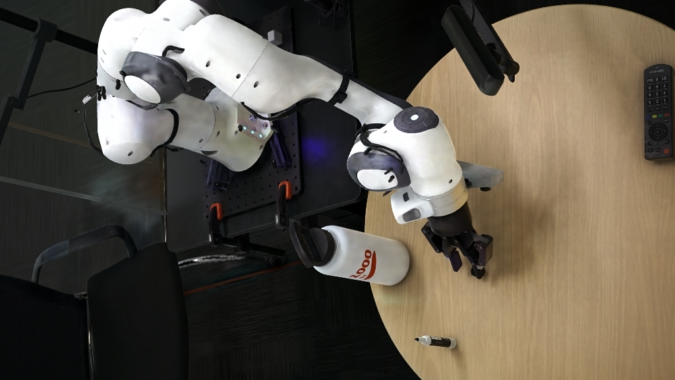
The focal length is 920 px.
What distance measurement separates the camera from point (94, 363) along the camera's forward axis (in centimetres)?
281.6

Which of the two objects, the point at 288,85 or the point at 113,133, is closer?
the point at 288,85

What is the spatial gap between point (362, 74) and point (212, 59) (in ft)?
4.834

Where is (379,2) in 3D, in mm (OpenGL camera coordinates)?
(132, 589, -2891)

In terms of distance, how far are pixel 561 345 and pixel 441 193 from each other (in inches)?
13.26

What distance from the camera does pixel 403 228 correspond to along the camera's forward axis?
5.953ft

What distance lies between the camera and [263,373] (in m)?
2.913

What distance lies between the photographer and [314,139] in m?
1.997

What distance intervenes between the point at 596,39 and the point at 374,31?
4.348 feet

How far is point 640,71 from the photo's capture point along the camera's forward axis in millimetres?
1557

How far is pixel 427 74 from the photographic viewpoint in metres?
1.846

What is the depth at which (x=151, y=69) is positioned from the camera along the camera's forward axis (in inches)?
57.72

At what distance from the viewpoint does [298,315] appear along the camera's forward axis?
286.3 centimetres

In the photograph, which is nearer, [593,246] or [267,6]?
[593,246]

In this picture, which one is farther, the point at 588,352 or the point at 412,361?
the point at 412,361

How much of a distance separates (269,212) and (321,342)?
0.855 m

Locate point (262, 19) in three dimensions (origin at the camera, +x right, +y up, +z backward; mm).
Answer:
(-178, 402, -2163)

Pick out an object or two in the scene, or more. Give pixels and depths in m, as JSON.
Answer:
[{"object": "black lid", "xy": [322, 241], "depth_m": 1.627}, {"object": "white bottle", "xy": [358, 260], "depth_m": 1.666}, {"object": "marker", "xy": [423, 340], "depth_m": 1.617}]
